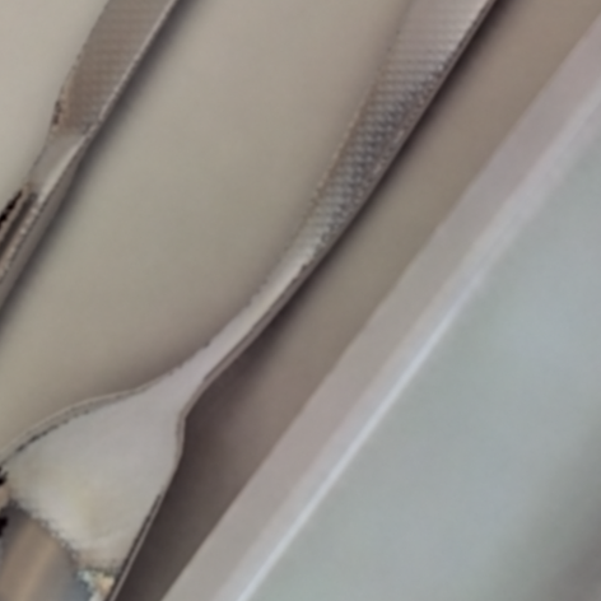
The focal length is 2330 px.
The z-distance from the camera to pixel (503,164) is 0.266 m.
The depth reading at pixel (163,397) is 0.347 m.
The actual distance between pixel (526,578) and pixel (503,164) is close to 0.053 m.
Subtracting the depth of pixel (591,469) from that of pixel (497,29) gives 0.079 m.
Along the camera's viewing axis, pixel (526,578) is 0.285 m out.
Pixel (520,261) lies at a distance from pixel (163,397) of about 0.097 m.
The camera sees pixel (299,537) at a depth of 0.264 m.
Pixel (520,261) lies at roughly 0.264 m from the camera.
